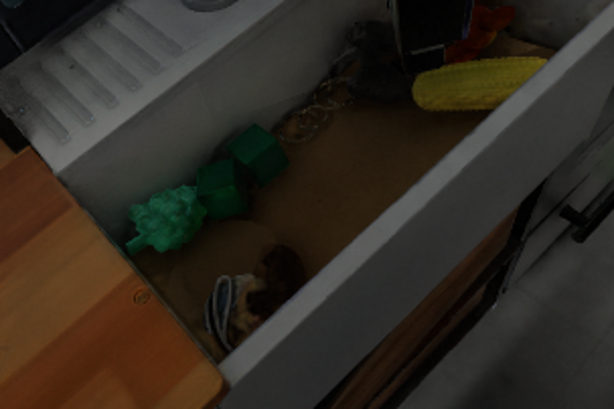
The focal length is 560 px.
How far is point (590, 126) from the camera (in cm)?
43.7
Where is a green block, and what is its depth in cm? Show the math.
Location: (219, 195)
Opposite edges: (214, 164), (229, 216)
Apparent span = sqrt((229 - 214)**2 + (216 - 164)**2) = 54 px
True span ~ 3.9 cm
Depth = focal length * true span / apparent span = 560 * 3.9 / 54 = 40.4 cm
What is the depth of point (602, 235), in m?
0.82
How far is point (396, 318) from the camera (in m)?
0.39
